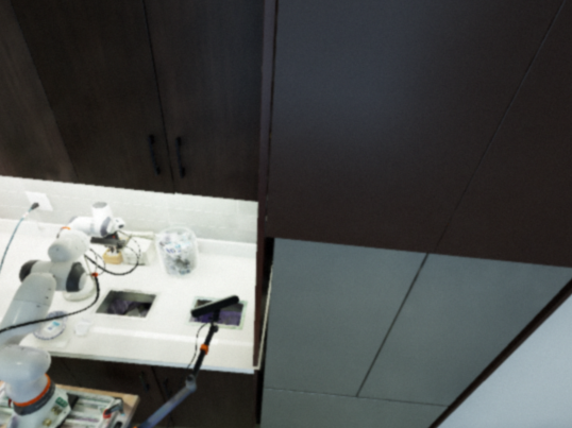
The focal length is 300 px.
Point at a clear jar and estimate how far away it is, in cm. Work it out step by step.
Pixel: (175, 266)
Edge pixels: (172, 224), (183, 277)
Size in the image = sqrt((183 - 172)^2 + (277 - 224)^2) = 54 px
Real size ≈ 30.4 cm
Distance = focal length * real size / size in the image = 300 * 30.4 / 54 = 168.9 cm
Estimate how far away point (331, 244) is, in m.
0.90
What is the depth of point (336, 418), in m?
1.65
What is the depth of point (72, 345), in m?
1.36
